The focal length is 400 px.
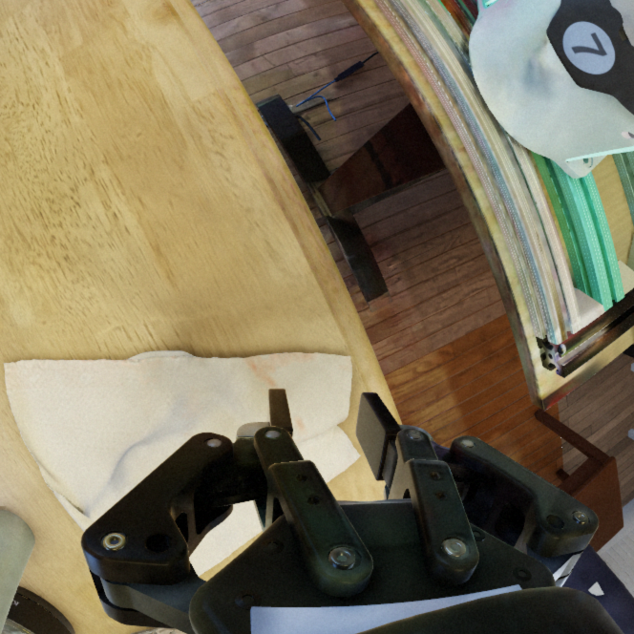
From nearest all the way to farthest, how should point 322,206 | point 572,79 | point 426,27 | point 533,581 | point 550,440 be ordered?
point 533,581 → point 572,79 → point 426,27 → point 322,206 → point 550,440

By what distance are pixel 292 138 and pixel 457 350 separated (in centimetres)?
84.8

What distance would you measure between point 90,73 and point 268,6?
1151mm

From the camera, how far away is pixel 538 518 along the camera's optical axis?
8.6 cm

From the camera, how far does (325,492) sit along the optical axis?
8.7cm

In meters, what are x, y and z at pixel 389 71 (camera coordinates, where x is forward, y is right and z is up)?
(1.115, 0.251, 0.796)

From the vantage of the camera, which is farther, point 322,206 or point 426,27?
point 322,206

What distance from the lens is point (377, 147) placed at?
524mm

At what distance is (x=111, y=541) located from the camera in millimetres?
66

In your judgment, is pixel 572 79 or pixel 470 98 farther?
pixel 470 98

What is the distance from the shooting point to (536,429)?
55.89 inches

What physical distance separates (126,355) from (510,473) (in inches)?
10.07

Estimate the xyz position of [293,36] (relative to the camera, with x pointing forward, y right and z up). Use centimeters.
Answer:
(105.4, -4.2, 89.4)

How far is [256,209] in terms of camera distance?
0.864ft

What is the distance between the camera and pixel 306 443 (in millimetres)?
294

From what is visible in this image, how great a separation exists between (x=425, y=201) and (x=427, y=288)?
0.905 ft

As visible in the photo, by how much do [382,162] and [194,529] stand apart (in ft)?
1.78

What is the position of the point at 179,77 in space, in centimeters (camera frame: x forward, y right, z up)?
(23.8, -9.0, 17.4)

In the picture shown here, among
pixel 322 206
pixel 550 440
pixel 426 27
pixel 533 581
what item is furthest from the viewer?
pixel 550 440

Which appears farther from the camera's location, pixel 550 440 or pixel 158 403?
pixel 550 440

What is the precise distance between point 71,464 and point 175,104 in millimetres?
294

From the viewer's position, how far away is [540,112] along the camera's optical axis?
239mm

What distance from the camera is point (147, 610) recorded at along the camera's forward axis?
63 millimetres
